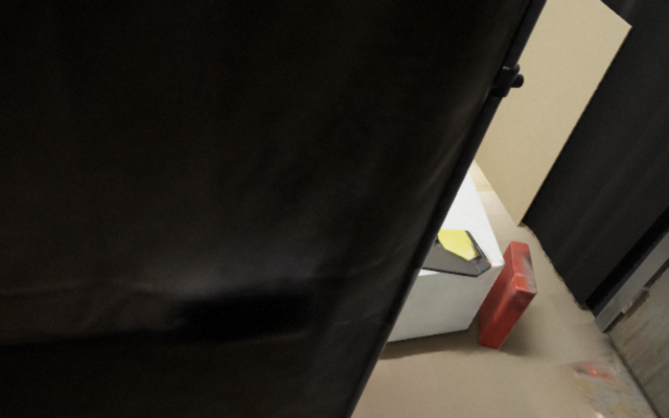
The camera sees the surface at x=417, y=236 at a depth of 678 mm.
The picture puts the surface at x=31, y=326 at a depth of 571 mm.
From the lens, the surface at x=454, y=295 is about 1598 mm away.
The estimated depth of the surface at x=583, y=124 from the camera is 1817 mm.
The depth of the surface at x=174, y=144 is 474 mm.
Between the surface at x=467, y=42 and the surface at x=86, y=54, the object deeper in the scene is the surface at x=467, y=42.
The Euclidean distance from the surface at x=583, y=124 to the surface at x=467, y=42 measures 1512 mm.
